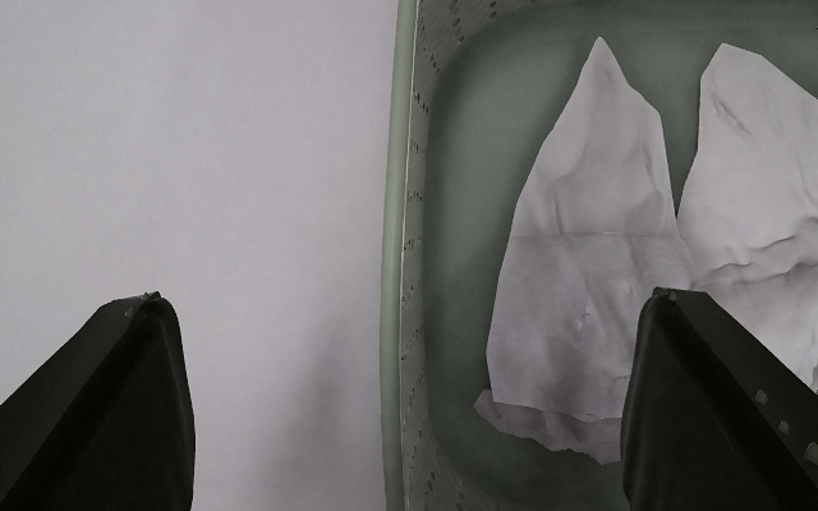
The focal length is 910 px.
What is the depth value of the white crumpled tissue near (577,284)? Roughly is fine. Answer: I'd estimate 19 cm.
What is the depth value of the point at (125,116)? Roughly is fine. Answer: I'd estimate 21 cm.
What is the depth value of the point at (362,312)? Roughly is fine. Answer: I'd estimate 22 cm.
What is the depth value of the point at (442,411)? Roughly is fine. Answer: I'd estimate 22 cm.
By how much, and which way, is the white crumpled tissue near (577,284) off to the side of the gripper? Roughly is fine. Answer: 4 cm right, approximately.
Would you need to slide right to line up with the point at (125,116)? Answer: Nope.
